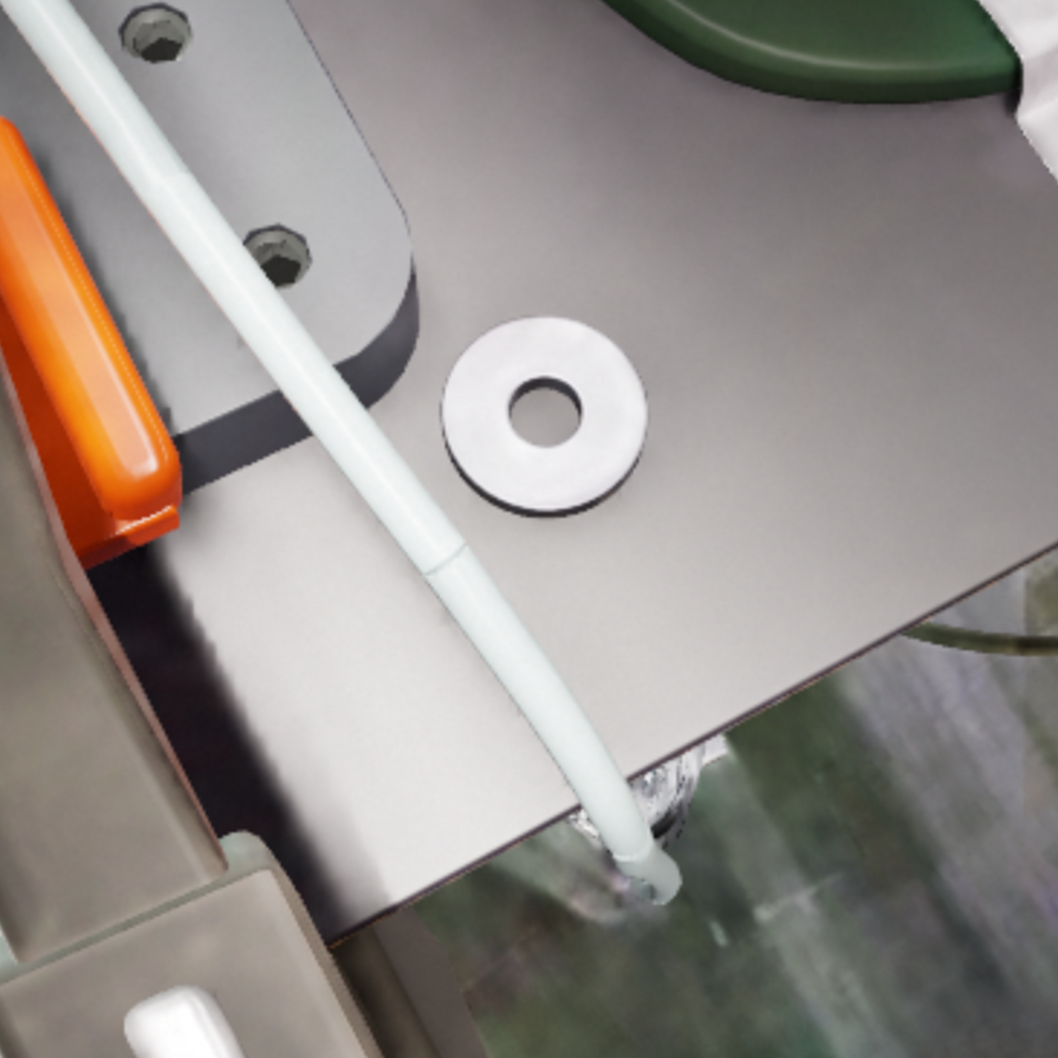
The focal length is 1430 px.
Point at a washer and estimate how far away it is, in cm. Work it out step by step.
Pixel: (596, 377)
Edge pixels: (439, 416), (646, 416)
Apparent size = 646 - 439 = 207 px
Actual size ≈ 2.0 cm
Depth = focal length × actual size / apparent size = 1430 × 2.0 / 207 = 13.8 cm
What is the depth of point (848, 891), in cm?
97.2
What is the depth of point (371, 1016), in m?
0.167
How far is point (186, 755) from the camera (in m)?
0.130
